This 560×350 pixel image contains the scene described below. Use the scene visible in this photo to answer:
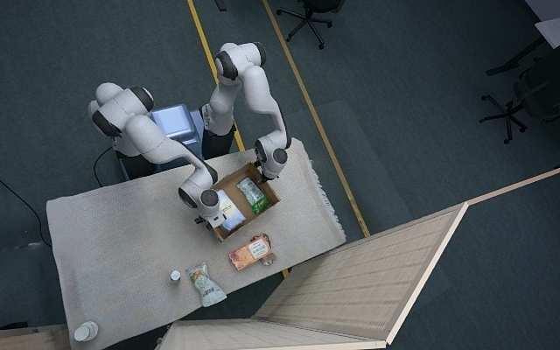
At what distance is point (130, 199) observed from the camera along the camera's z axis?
1.63 meters

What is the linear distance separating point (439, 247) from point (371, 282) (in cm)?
28.2

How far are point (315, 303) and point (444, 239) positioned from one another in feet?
2.22

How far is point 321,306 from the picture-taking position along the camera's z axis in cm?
127.3

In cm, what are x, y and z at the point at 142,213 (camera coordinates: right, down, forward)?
(-69.8, 19.7, 161.6)

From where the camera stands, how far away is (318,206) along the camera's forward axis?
74.84 inches

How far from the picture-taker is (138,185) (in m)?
1.66

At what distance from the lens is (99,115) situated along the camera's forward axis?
1077mm

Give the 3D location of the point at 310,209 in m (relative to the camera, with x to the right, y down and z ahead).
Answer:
(0.178, 0.204, 1.877)

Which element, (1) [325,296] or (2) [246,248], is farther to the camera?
(2) [246,248]

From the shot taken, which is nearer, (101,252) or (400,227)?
(400,227)

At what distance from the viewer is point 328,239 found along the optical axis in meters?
1.84

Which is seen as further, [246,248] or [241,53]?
[246,248]

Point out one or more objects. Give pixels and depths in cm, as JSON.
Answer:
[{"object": "folding screen", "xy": [360, 304], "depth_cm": 99.9}, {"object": "snack bag", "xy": [251, 192], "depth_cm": 170.6}, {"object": "orange cookie box", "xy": [260, 249], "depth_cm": 165.1}]

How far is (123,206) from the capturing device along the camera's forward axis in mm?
1604

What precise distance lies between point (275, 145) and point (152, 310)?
0.95 metres

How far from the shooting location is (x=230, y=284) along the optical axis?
1.60 meters

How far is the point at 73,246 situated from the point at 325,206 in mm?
1311
